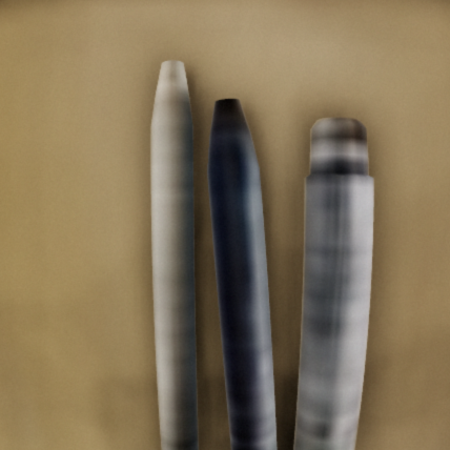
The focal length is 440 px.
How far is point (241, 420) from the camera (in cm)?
10.9
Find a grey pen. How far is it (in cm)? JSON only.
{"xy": [174, 269], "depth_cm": 10.7}
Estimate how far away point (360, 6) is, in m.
0.112
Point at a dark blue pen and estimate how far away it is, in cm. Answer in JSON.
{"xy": [249, 425], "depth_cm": 10.8}
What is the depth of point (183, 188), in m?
0.106
